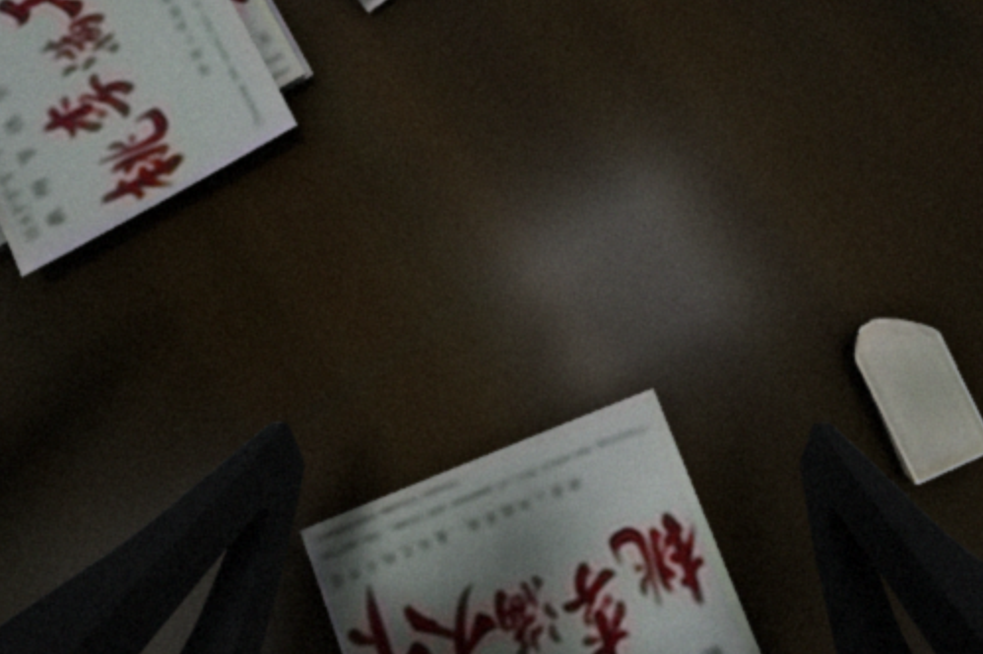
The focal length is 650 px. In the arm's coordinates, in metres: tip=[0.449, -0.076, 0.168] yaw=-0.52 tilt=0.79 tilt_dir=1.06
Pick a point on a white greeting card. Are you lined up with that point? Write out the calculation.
White greeting card: pixel (607, 619)
Going straight down, the gripper lands at: (563, 411)
Offset right in the picture ≈ 0.014 m
Offset up in the picture ≈ -0.058 m
Picture right, in the arm's axes = (cos(yaw), sin(yaw)) = (cos(-0.52), sin(-0.52)) = (0.868, -0.497)
Picture up, in the arm's axes = (-sin(yaw), cos(yaw)) = (0.497, 0.868)
Move = offset right × picture right + offset up × picture up = 0.014 × (0.868, -0.497) + (-0.058) × (0.497, 0.868) = (-0.017, -0.057) m
Goal = tip + move = (0.449, -0.076) + (-0.017, -0.057) = (0.432, -0.133) m
Distance to move = √((-0.017)² + (-0.057)²) = 0.059 m
Lined up (within 0.02 m)? 0.059 ≥ 0.02, so no
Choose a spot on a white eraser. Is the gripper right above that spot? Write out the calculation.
White eraser: pixel (913, 373)
Going straight down, the gripper lands at: (563, 411)
Offset right in the picture ≈ 0.100 m
Offset up in the picture ≈ 0.012 m
Picture right, in the arm's axes = (cos(yaw), sin(yaw)) = (cos(-0.52), sin(-0.52)) = (0.868, -0.497)
Picture up, in the arm's axes = (-sin(yaw), cos(yaw)) = (0.497, 0.868)
Move = offset right × picture right + offset up × picture up = 0.100 × (0.868, -0.497) + 0.012 × (0.497, 0.868) = (0.093, -0.039) m
Goal = tip + move = (0.449, -0.076) + (0.093, -0.039) = (0.542, -0.115) m
Distance to move = √(0.093² + (-0.039)²) = 0.101 m
Lined up (within 0.02 m)? 0.101 ≥ 0.02, so no
